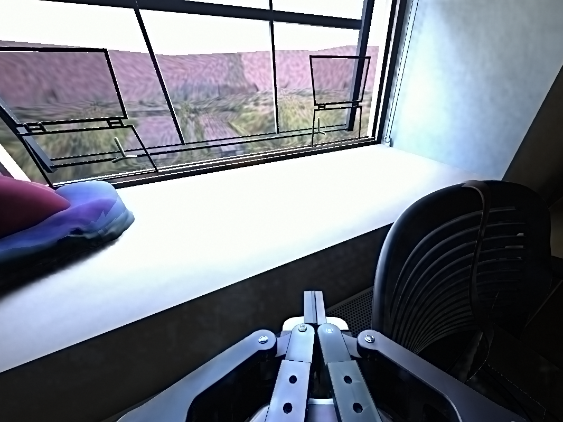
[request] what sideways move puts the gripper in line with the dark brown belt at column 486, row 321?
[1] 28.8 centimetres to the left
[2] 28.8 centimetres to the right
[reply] [2] 28.8 centimetres to the right
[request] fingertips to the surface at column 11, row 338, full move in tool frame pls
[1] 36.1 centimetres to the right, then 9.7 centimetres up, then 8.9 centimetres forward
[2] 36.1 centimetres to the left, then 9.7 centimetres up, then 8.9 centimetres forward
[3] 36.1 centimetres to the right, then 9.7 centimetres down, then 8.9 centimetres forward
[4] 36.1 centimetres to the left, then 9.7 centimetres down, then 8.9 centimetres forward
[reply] [4] 36.1 centimetres to the left, then 9.7 centimetres down, then 8.9 centimetres forward
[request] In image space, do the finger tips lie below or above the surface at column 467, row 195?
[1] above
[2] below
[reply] [2] below
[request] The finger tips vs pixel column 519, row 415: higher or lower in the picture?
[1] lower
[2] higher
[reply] [2] higher
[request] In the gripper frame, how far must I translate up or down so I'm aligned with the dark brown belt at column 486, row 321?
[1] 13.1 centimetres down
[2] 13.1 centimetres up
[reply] [1] 13.1 centimetres down
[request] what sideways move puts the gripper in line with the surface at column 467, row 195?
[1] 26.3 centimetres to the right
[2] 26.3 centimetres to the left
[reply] [1] 26.3 centimetres to the right
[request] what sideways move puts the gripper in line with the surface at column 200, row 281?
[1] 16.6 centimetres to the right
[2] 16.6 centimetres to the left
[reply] [2] 16.6 centimetres to the left
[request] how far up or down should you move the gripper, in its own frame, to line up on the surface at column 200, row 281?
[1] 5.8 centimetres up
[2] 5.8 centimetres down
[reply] [2] 5.8 centimetres down
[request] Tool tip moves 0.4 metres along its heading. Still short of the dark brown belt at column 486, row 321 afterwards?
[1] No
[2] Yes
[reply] [1] No
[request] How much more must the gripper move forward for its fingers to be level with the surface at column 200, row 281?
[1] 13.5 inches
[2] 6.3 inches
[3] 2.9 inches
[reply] [2] 6.3 inches
